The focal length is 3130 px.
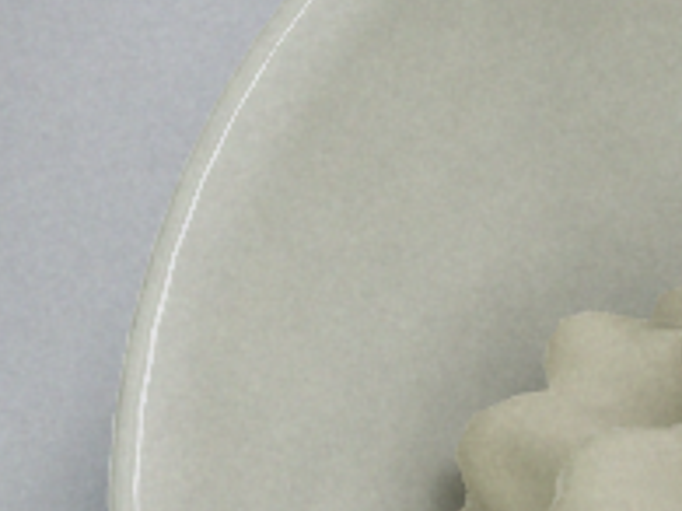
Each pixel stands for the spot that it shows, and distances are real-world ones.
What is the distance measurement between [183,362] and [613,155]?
4.7cm

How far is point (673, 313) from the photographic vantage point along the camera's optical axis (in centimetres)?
23.9

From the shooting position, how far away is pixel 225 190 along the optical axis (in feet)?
0.686

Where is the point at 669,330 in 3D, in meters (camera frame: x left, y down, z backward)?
(-0.024, 0.005, -0.226)

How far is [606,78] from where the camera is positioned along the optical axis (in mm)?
235

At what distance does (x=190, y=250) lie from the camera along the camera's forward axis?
20.7cm

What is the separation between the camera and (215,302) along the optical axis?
0.211 metres

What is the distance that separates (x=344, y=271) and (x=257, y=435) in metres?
0.015

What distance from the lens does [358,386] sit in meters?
0.229

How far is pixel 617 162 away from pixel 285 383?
0.036 m

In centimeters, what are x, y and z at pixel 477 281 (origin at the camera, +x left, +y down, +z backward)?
(-1.0, 0.2, -23.7)

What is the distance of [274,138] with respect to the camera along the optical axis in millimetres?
212

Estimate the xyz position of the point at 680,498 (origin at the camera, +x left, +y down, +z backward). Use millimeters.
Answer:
(-23, 16, -210)

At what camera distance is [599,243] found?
24.3 centimetres

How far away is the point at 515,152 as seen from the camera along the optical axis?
234 mm
